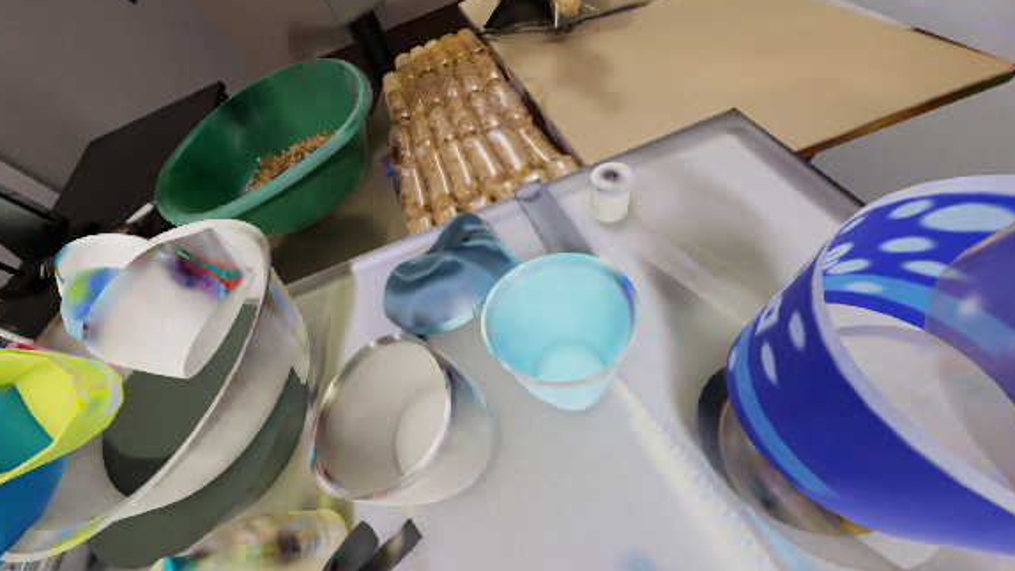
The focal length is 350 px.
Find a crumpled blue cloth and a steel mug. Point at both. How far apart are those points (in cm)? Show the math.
Crumpled blue cloth: at (464, 267), depth ≈ 32.4 cm
Steel mug: at (389, 437), depth ≈ 28.5 cm
Offset in the image plane ≈ 14.9 cm
Depth offset = 32.4 - 28.5 = 3.9 cm
Distance = √(offset in the image plane² + depth offset²) = √(14.9² + 3.9²) = 15.4 cm
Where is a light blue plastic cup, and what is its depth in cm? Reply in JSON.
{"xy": [566, 356], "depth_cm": 29.4}
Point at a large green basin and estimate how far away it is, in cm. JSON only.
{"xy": [197, 172], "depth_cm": 83.8}
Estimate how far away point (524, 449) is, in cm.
26.9
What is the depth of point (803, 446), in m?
0.117
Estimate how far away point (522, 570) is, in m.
0.232
